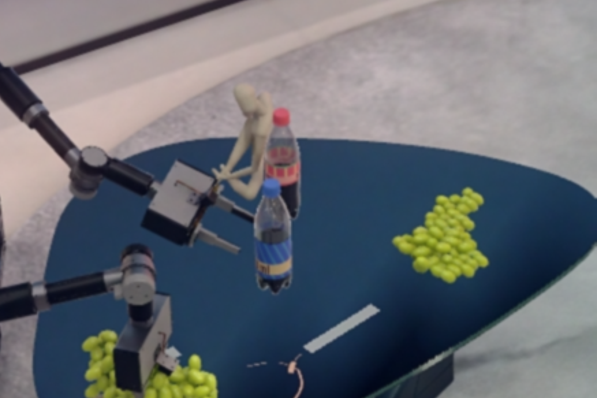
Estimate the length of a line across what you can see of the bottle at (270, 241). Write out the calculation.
Physical span: about 6.1 cm
Opposite edges: (255, 242), (290, 241)
Apparent span = sqrt((290 - 255)^2 + (242 - 241)^2) = 35 px
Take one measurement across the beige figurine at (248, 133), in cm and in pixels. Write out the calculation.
Physical span: about 19.1 cm
Opposite edges: (233, 189), (260, 93)
Apparent span = sqrt((260 - 233)^2 + (189 - 93)^2) = 100 px
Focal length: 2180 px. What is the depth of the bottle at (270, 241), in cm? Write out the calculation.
Depth = focal length * physical span / apparent span = 2180 * 6.1 / 35 = 379.9 cm
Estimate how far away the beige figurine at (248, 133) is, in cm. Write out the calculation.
Depth = focal length * physical span / apparent span = 2180 * 19.1 / 100 = 416.4 cm
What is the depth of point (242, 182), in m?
4.097
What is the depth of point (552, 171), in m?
4.721
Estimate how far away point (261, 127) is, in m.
3.999
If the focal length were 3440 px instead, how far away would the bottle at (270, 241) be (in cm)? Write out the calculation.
Depth = focal length * physical span / apparent span = 3440 * 6.1 / 35 = 599.5 cm
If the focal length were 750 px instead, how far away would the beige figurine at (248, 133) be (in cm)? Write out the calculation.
Depth = focal length * physical span / apparent span = 750 * 19.1 / 100 = 143.3 cm
